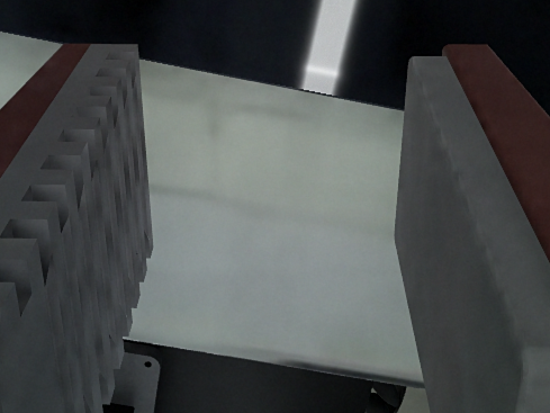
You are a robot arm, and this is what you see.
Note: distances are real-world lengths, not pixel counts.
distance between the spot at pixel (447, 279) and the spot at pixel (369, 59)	8.1 centimetres.
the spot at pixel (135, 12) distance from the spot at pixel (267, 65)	2.2 centimetres.
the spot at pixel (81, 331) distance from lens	5.2 centimetres.
